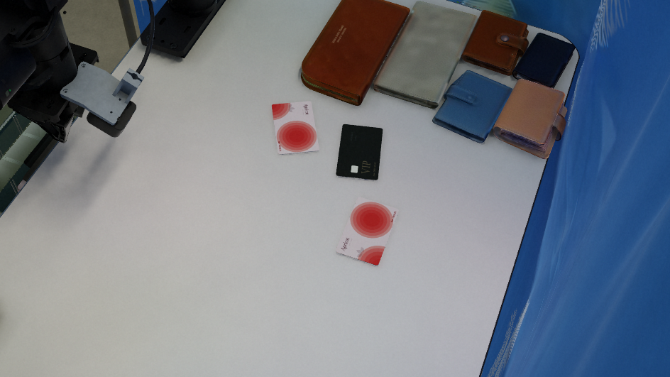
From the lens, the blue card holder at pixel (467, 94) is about 110.7 cm away.
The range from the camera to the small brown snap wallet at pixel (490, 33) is 117.4 cm.
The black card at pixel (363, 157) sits 105.2 cm from the camera.
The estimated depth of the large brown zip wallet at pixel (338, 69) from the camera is 111.8 cm.
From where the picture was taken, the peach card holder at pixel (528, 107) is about 108.7 cm away.
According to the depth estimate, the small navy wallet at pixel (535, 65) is 114.0 cm from the camera.
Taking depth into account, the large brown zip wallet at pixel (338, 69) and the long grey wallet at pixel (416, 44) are 12.8 cm apart.
